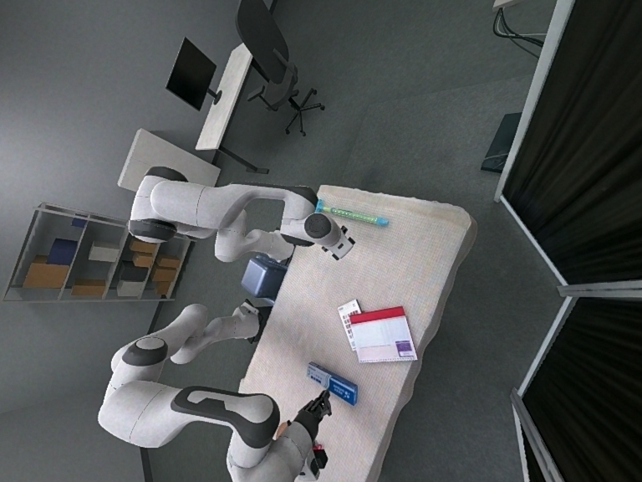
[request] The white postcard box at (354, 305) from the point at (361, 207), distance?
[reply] 43.8 cm
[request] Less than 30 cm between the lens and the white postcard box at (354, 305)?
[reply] no
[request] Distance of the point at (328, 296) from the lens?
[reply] 89.5 cm
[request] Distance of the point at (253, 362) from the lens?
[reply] 108.1 cm
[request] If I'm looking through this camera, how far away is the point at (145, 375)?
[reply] 54.3 cm
